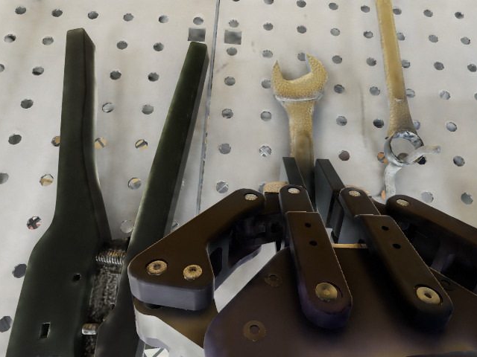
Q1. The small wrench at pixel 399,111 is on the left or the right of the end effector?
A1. Right!

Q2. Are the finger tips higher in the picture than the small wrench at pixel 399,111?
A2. No.

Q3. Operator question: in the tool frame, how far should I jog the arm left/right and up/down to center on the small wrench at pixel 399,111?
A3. The gripper should go 0.055 metres right and 0.032 metres up.

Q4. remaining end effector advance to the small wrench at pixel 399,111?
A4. The small wrench at pixel 399,111 is 0.015 metres ahead.

